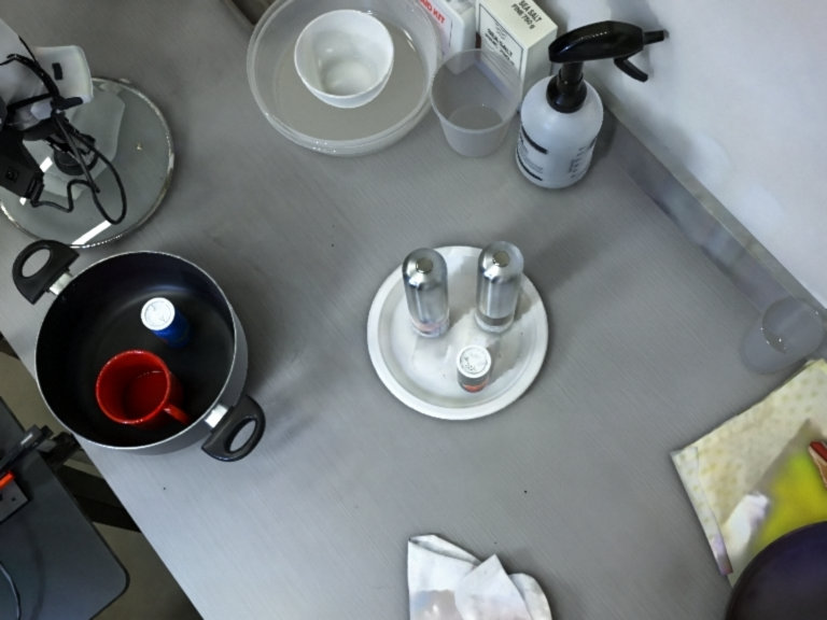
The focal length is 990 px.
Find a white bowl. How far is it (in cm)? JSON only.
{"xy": [356, 62], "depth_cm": 136.5}
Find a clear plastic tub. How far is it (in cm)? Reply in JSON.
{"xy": [473, 121], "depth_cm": 136.3}
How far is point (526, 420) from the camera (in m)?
1.243
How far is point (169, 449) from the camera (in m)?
1.200
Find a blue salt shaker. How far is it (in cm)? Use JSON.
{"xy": [156, 316], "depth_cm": 120.6}
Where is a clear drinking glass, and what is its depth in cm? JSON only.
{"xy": [772, 330], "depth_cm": 124.7}
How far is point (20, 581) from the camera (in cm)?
117.5
